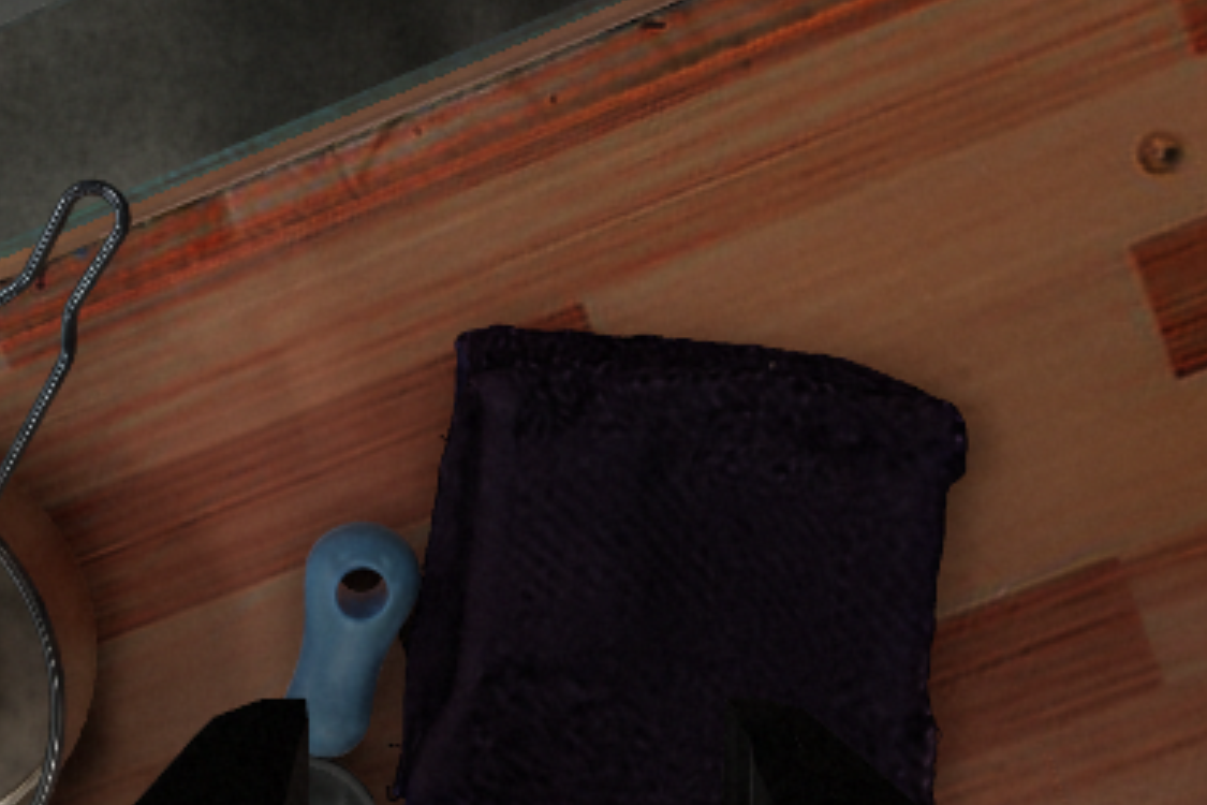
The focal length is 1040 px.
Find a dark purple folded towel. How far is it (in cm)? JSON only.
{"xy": [687, 549], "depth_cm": 20.8}
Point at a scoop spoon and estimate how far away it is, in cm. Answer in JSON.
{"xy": [355, 655], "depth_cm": 20.5}
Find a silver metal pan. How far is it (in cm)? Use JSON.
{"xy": [8, 619], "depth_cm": 22.3}
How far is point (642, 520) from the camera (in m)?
0.206
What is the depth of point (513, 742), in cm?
20.8
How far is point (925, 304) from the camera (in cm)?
21.6
